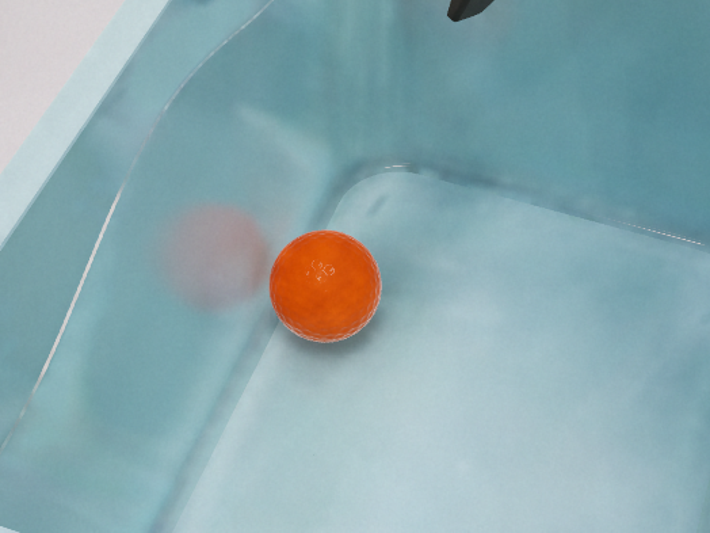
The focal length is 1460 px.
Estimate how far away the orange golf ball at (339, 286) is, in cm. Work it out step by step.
Physical span ≈ 4.2 cm
Edges: (269, 286), (381, 286)
Span in pixels = 381 - 269 = 112 px
Depth = focal length · physical span / span in pixels = 1460 · 4.2 / 112 = 54.8 cm
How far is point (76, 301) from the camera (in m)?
0.41
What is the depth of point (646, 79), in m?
0.56
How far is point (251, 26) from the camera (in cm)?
49.1
